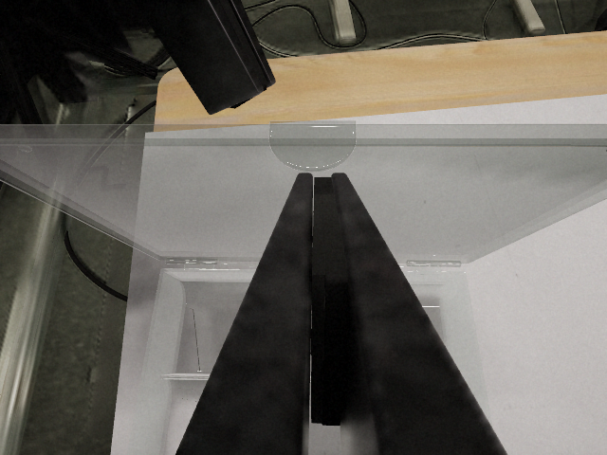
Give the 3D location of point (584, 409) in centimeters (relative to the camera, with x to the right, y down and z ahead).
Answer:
(17.4, 11.3, 20.0)

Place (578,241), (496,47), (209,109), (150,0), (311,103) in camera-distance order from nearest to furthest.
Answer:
(150,0), (209,109), (578,241), (311,103), (496,47)

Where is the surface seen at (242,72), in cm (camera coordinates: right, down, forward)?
(-2.2, -5.5, 11.5)

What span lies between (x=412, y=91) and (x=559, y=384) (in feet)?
0.879

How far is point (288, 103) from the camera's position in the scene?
1.045 feet

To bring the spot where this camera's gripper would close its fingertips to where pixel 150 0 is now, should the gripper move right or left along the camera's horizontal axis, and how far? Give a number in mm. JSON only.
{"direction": "left", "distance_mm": 57}

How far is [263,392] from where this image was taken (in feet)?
0.079

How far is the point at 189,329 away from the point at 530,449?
22.5cm

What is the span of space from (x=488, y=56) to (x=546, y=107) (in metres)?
0.091

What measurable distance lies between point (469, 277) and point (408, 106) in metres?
0.175

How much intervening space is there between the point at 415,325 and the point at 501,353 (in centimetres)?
23.0

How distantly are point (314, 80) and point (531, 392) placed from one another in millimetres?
314

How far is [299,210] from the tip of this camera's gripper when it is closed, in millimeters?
34

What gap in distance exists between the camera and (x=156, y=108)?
320 mm

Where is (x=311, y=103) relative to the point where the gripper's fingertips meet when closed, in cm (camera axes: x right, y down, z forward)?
(0.3, -12.1, 22.5)

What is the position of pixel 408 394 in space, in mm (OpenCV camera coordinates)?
(8, 12, 24)

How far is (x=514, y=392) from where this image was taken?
204 millimetres

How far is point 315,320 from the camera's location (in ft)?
0.136

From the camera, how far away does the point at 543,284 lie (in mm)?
228

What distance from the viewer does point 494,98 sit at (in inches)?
12.43

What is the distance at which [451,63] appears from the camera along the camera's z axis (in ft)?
1.093

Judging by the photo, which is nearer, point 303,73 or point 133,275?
point 133,275

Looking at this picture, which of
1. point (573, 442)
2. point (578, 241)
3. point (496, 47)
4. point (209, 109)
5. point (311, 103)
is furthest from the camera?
point (496, 47)

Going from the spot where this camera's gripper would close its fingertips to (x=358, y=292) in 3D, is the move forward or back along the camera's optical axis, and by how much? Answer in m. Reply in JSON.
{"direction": "back", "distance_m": 0.057}

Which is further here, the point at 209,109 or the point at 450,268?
the point at 450,268

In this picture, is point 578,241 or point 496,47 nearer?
point 578,241

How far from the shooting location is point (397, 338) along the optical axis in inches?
1.15
